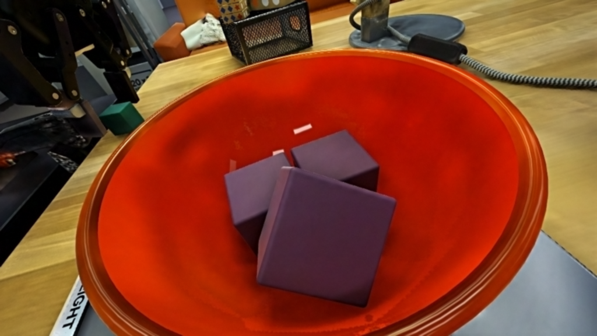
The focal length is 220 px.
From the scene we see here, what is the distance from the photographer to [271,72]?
0.105 meters

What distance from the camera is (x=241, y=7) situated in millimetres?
282

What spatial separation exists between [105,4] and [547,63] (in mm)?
431

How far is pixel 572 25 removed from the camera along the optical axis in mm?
246

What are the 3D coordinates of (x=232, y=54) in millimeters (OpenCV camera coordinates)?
(-116, -198, 384)

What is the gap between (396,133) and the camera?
9.3cm

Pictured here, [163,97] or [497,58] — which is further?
[163,97]

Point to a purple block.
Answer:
(330, 232)

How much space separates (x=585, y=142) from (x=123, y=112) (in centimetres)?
38.1

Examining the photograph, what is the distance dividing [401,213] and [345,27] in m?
0.417

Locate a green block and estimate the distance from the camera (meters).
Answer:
[116, 121], 0.238 meters

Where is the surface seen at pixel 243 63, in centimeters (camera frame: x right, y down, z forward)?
(-8.4, -16.1, 33.9)

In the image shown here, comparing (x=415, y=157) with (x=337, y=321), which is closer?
(x=337, y=321)

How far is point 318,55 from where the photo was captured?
100mm

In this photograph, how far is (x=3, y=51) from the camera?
0.141m

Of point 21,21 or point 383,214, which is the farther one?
point 21,21

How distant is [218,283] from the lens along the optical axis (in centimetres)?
6.7

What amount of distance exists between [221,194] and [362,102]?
7.8 centimetres

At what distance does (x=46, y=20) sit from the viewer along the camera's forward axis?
0.553 ft
